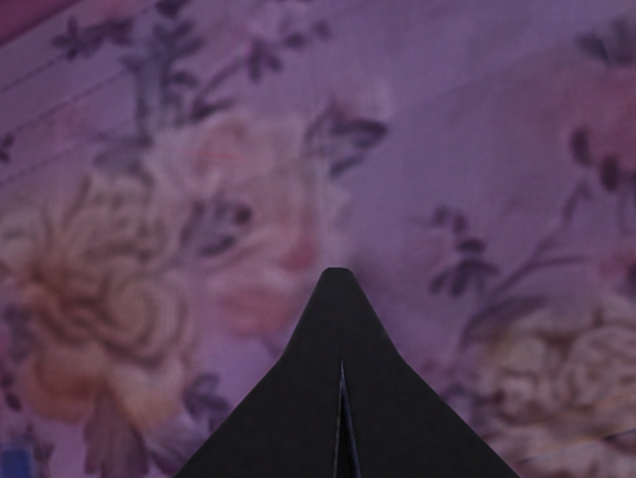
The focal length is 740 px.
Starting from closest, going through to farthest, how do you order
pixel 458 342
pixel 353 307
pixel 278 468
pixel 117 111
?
pixel 278 468 < pixel 353 307 < pixel 458 342 < pixel 117 111

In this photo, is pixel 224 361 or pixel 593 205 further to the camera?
pixel 224 361

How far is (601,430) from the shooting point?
123 millimetres

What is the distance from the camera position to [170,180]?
0.151 m

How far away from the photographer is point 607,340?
0.123 meters

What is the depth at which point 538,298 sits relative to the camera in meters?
0.127

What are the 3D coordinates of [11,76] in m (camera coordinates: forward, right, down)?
(0.162, -0.066, -0.035)

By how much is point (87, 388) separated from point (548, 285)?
96 millimetres

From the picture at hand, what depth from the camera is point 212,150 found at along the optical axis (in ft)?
0.486

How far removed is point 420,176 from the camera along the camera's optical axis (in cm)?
13.5

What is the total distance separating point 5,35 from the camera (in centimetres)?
16.2

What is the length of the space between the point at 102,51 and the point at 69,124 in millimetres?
17

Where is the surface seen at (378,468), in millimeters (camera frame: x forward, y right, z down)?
(71, 6, 22)

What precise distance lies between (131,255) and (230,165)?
0.029 metres

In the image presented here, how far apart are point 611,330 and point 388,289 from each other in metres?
0.039

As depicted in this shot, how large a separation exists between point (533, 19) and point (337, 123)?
0.127 ft

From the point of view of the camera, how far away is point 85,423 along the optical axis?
0.513 feet

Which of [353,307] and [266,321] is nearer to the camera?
[353,307]

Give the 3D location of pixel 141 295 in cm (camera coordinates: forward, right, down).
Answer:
(15.3, -3.6, 1.2)

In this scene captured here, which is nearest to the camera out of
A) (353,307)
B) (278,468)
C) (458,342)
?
(278,468)

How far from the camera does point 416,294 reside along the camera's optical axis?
134 millimetres

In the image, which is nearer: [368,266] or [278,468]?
[278,468]

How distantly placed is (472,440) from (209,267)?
0.083 m
